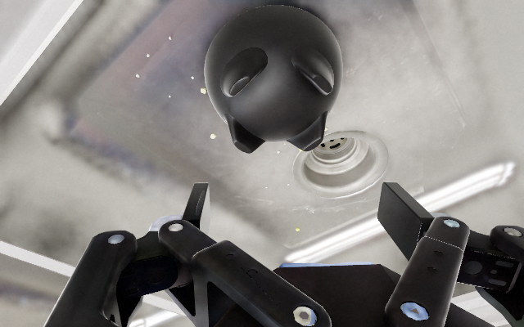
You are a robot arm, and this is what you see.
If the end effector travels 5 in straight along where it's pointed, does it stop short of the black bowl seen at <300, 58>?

Nope

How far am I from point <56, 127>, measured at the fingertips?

10.0 in

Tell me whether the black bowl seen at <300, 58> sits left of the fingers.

Nope

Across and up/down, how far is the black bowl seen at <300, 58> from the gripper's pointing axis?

0.7 in to the right, 2.4 in up

